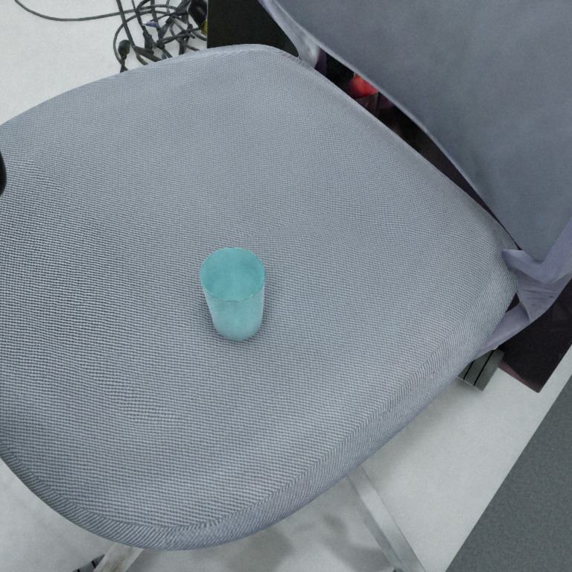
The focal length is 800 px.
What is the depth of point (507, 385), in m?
1.185
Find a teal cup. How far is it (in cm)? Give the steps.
Location: (243, 291)
Opposite edges: (204, 293), (264, 293)
Apparent size = 264 - 204 = 60 px
True size ≈ 4.4 cm
Distance from the camera = focal length × true size / apparent size = 800 × 4.4 / 60 = 58.7 cm
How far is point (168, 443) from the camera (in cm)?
58.2
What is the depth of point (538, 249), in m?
0.650
